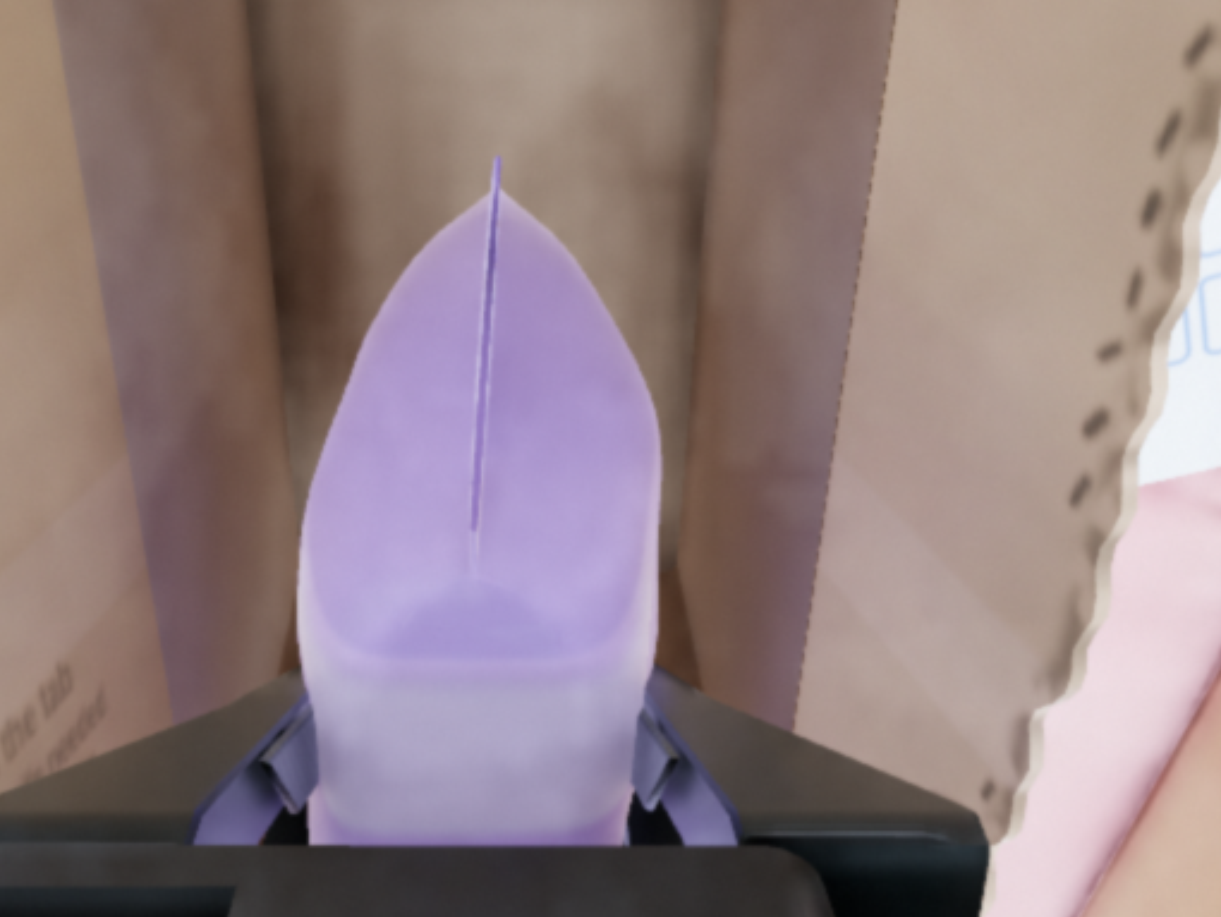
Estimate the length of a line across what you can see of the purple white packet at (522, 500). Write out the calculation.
True span ~ 4.1 cm
Edges: (307, 500), (660, 500)
Span in the image = 660 - 307 = 353 px
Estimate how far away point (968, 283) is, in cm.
16.3
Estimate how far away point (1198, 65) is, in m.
0.124
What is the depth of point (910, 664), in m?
0.189
